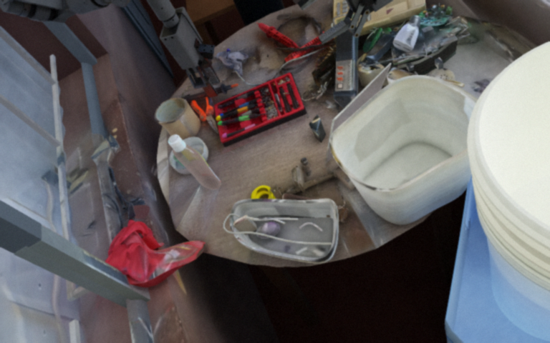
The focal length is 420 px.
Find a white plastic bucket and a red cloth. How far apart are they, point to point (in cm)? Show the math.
White plastic bucket: pixel (400, 136), depth ≈ 82.0 cm
Red cloth: pixel (134, 249), depth ≈ 80.1 cm
Offset in the image plane ≈ 55.4 cm
Depth offset = 82.0 − 80.1 = 1.9 cm
Straight-line distance = √(offset in the image plane² + depth offset²) = √(55.4² + 1.9²) = 55.4 cm
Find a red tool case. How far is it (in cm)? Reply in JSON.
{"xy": [275, 86], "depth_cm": 106.1}
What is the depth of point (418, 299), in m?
1.38
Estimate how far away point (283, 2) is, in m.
2.56
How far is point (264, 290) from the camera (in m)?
1.58
